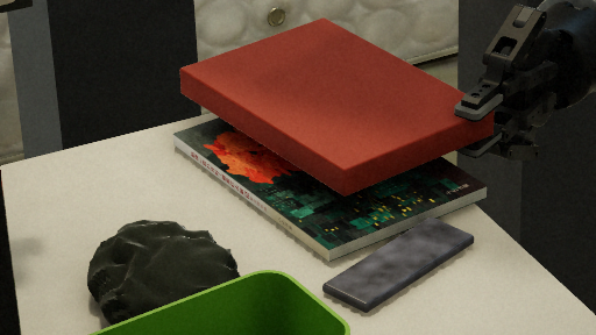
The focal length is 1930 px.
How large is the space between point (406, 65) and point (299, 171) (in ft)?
0.434

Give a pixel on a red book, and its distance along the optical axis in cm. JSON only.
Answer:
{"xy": [335, 93], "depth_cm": 147.3}

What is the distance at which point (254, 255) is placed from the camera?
4.509 feet

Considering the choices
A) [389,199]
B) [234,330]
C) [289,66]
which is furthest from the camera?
[289,66]

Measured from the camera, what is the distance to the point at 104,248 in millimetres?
1345

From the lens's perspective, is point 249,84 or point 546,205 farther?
point 546,205

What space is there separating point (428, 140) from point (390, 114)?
43 mm

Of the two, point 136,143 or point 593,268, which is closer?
point 136,143

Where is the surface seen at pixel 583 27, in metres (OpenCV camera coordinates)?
(0.224, -0.110, 1.515)

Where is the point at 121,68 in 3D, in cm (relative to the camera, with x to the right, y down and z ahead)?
(-16.3, -9.2, 178.4)

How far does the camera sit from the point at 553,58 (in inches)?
59.30

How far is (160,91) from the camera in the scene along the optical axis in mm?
1814

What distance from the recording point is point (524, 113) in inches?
58.50

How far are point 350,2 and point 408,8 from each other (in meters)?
0.085

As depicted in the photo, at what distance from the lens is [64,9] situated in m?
1.731

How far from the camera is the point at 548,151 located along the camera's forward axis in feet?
6.756

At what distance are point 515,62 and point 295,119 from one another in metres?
0.171

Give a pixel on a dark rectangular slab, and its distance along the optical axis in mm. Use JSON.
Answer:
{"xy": [418, 241], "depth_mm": 1368}

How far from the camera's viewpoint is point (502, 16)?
2.011 meters
